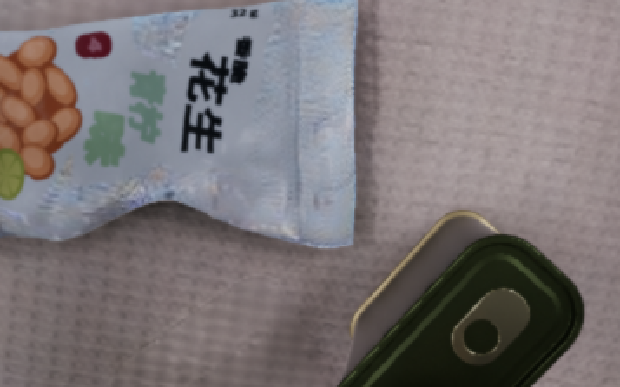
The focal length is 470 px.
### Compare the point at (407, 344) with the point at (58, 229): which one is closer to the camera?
The point at (407, 344)

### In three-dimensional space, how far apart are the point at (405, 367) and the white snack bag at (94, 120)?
170 mm

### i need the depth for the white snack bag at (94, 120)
230 mm

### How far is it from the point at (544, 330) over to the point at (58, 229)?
200 mm

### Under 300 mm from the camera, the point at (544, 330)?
Yes

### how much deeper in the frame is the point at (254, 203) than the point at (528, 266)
66 mm

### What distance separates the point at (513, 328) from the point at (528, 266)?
22 mm

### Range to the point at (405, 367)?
152 mm

